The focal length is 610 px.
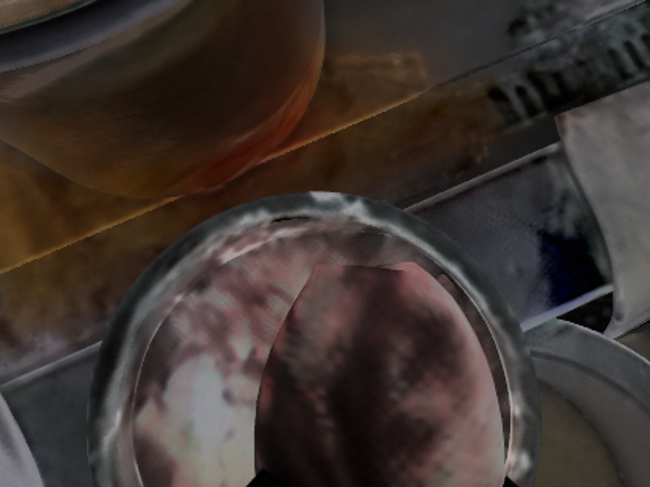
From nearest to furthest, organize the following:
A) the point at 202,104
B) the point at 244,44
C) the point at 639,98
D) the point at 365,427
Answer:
the point at 365,427, the point at 244,44, the point at 202,104, the point at 639,98

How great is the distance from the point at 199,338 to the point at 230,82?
10.1cm

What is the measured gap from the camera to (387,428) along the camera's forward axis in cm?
9.1

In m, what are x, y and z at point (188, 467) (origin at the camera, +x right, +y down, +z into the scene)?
(-0.052, 0.085, 0.236)

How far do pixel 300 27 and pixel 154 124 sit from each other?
0.260 ft

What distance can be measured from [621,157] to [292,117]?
17.3 centimetres

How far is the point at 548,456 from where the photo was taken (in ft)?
1.496

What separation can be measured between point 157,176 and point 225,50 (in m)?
0.115

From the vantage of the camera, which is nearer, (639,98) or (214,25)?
(214,25)

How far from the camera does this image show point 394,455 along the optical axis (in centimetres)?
9.1

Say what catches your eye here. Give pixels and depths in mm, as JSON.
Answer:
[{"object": "white cloth", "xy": [632, 169], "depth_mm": 288}]

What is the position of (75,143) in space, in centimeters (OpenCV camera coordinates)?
(-9.9, -4.0, 24.7)

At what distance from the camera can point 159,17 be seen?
0.551 ft

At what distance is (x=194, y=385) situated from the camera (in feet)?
0.777

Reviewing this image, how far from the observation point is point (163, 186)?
1.098 feet

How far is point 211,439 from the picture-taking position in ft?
0.773

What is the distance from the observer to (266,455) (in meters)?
0.105

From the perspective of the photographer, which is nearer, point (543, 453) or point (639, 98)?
point (639, 98)
